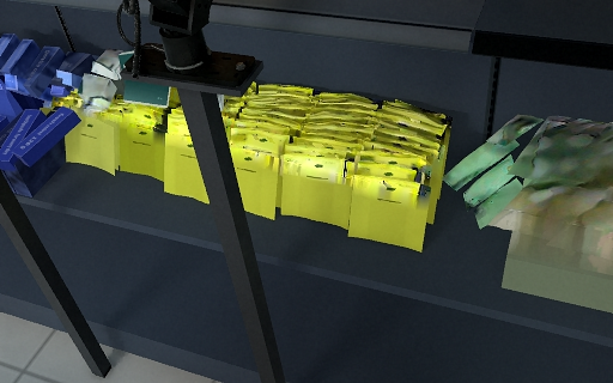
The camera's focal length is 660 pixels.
How far does the spot at pixel 211,83 lie from the point of view of this shot? No need to be exact.
1.0 m
Tell me the distance from the viewpoint to the spot at pixel 441,144. No need to be exact.
1.5 m
what depth is the spot at pixel 378,99 at
No need to be exact.
1.6 m
At what distance from the camera does the spot at pixel 390,131 appear? No need to be exact.
1.5 m
Is the spot at pixel 327,157 nearer than 0.93 m to the camera or not?
No
